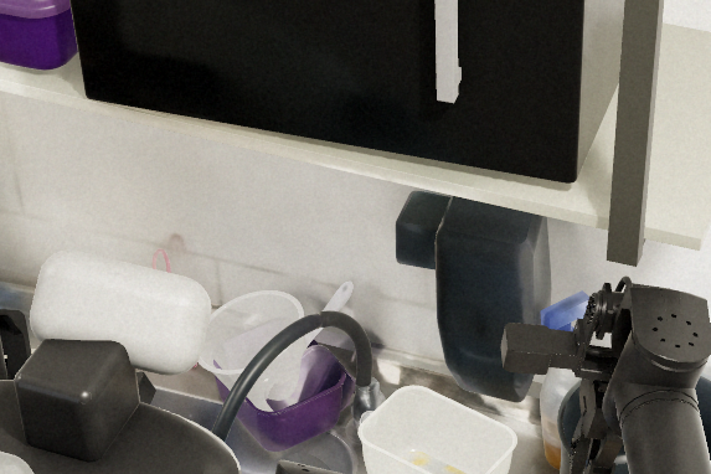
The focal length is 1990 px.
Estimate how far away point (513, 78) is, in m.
1.829
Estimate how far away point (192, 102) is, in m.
1.986
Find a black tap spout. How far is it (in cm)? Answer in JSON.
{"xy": [319, 321], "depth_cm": 235.6}
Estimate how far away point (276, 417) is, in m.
2.481
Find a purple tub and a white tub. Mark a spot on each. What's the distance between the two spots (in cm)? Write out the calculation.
Purple tub: at (282, 428), depth ≈ 249.9 cm
White tub: at (444, 454), depth ≈ 250.7 cm
Gap in the image plane ≈ 20.7 cm
Depth gap = 250.7 - 249.9 = 0.8 cm
Straight-line distance = √(gap in the image plane² + depth gap²) = √(20.7² + 0.8²) = 20.7 cm
